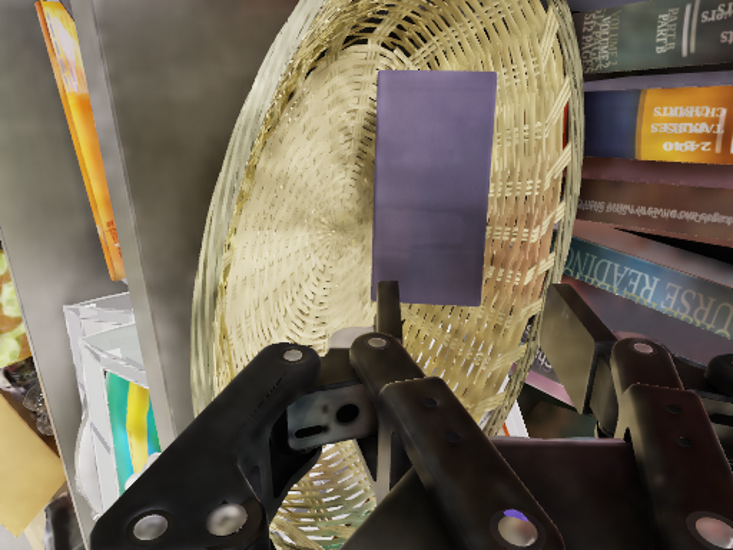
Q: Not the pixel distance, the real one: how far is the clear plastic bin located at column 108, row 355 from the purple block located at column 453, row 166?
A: Roughly 0.302 meters.
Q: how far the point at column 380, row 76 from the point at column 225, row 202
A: Around 0.068 meters.
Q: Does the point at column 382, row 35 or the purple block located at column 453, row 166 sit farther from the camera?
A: The point at column 382, row 35, by depth.
